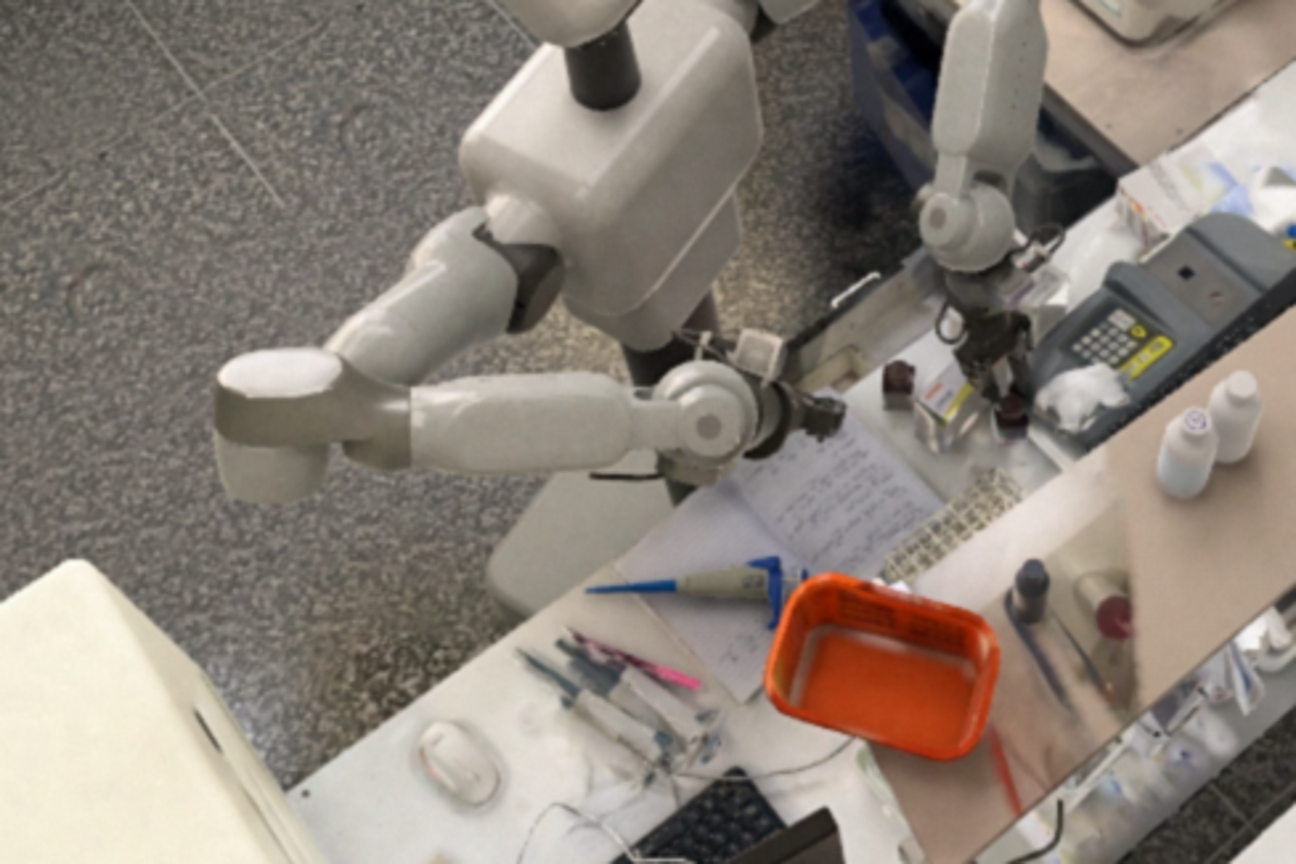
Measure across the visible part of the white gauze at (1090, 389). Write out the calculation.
True size ≈ 10.1 cm
Opposite edges: (1044, 417), (1120, 371)
Size in the image = √((1120 - 1044)² + (417 - 371)²) = 89 px
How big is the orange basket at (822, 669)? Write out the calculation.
True size ≈ 18.5 cm
Opposite edges: (776, 635), (993, 697)
Size in the image = √((993 - 776)² + (697 - 635)²) = 226 px
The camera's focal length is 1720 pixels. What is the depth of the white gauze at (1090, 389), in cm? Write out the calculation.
Depth = focal length · true size / size in the image = 1720 · 10.1 / 89 = 195.2 cm
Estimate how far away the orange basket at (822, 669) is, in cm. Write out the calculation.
Depth = focal length · true size / size in the image = 1720 · 18.5 / 226 = 140.8 cm
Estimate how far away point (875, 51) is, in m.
3.177
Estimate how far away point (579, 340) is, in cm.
319.7
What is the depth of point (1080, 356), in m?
2.023
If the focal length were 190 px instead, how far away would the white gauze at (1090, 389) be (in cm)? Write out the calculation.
Depth = focal length · true size / size in the image = 190 · 10.1 / 89 = 21.6 cm
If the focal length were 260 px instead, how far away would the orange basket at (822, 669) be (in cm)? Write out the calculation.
Depth = focal length · true size / size in the image = 260 · 18.5 / 226 = 21.3 cm
